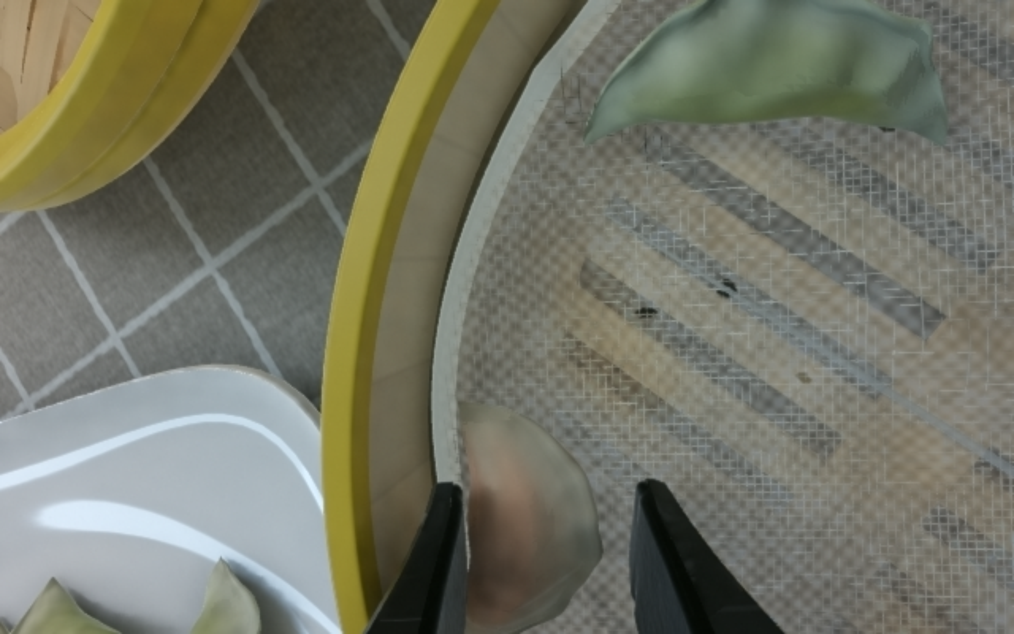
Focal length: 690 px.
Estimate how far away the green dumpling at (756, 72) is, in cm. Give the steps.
Actual size ≈ 4.9 cm
Edge pixels: (613, 72), (937, 73)
Size in the image = sqrt((937 - 613)^2 + (73 - 72)^2) = 324 px
Distance from the camera = focal length * actual size / size in the image = 690 * 4.9 / 324 = 10.4 cm
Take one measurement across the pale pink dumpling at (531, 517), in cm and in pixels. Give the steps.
Actual size ≈ 4.1 cm
Edge pixels: (529, 416), (534, 626)
Size in the image = sqrt((534 - 529)^2 + (626 - 416)^2) = 210 px
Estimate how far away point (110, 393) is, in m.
0.17
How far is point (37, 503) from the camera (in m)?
0.20
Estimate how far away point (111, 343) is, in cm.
20.6
